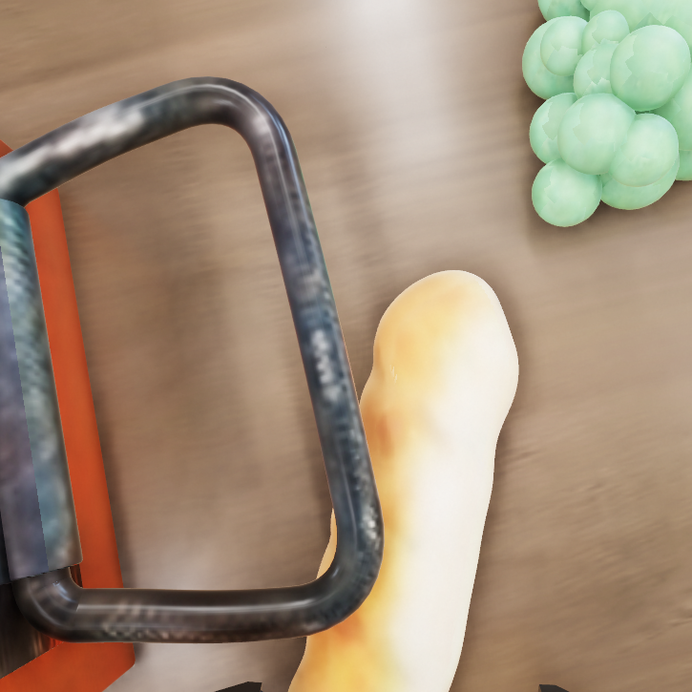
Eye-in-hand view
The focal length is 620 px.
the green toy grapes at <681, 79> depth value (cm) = 12.2
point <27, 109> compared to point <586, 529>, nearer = point <586, 529>
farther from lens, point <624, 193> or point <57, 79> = point <57, 79>
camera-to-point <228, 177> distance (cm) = 15.9
